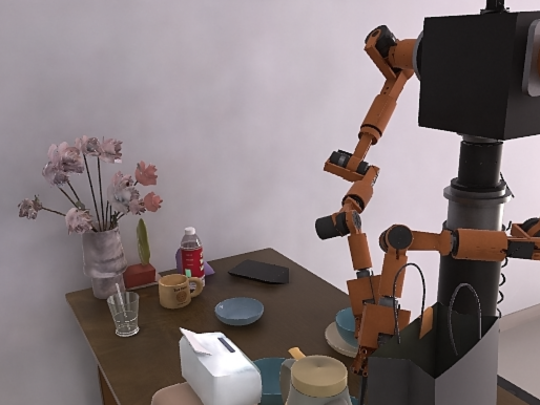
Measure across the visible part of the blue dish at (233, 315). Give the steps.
True span ≈ 13.6 cm
Edge pixels: (215, 311), (263, 311)
Span in pixels = 263 - 215 = 48 px
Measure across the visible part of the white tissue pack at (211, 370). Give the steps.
True span ≈ 9.6 cm
Edge pixels: (191, 386), (240, 350)
Span in pixels = √((240 - 191)² + (386 - 350)²) = 61 px
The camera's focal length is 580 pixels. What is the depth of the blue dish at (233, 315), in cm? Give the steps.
Depth = focal length · true span / span in pixels = 580 · 13.6 / 48 = 164.3 cm
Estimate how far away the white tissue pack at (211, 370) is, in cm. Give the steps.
Depth = focal length · true span / span in pixels = 580 · 9.6 / 61 = 91.3 cm
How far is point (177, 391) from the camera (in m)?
0.926
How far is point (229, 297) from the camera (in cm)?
176.6
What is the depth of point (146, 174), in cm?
168.8
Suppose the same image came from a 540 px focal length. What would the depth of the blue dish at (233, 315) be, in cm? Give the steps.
Depth = focal length · true span / span in pixels = 540 · 13.6 / 48 = 153.0 cm
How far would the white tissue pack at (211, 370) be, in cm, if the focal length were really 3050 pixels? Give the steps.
Depth = focal length · true span / span in pixels = 3050 · 9.6 / 61 = 480.0 cm
